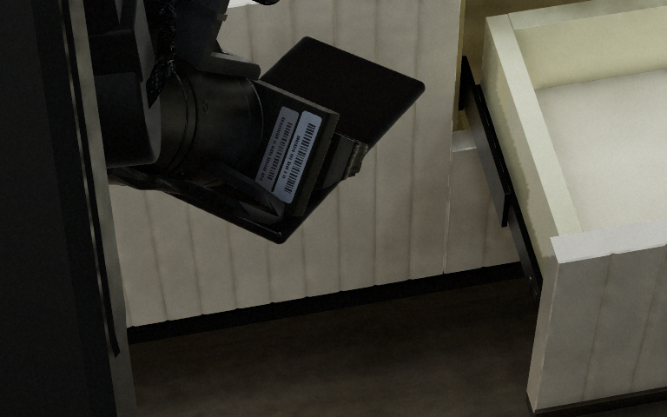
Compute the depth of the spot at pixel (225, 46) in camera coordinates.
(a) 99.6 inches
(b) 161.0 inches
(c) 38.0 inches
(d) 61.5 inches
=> (c)
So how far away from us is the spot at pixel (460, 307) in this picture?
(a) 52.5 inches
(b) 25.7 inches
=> (a)
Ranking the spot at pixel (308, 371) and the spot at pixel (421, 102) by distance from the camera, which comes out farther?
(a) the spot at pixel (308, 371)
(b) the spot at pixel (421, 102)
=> (a)
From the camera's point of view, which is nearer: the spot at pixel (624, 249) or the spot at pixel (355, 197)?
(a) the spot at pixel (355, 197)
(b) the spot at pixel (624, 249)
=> (b)
